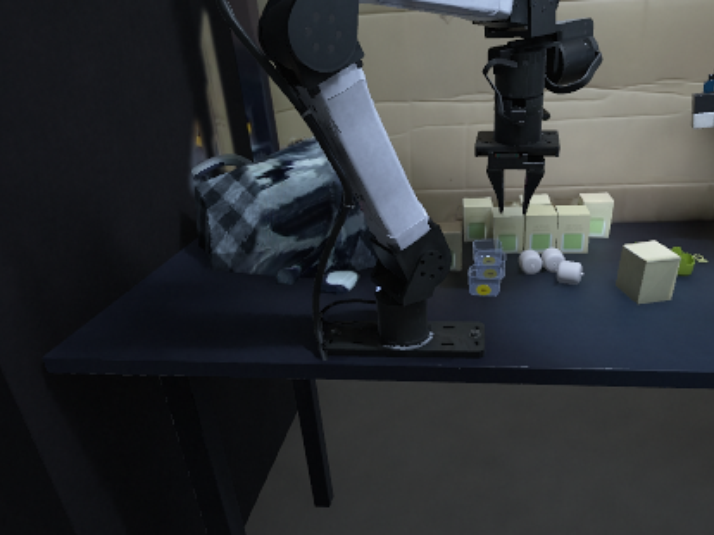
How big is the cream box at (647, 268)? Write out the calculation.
True size ≈ 9.4 cm
Edge pixels: (640, 303), (654, 240)
Size in the image = √((654 − 640)² + (303 − 240)²) = 65 px
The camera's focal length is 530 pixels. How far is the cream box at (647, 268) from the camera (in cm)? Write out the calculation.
Depth = focal length × true size ÷ size in the image = 530 × 9.4 ÷ 65 = 76.6 cm
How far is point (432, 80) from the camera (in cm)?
96.0
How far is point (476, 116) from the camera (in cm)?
97.3
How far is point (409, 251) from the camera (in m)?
0.58
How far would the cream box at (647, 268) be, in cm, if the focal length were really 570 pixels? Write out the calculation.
Depth = focal length × true size ÷ size in the image = 570 × 9.4 ÷ 65 = 82.4 cm
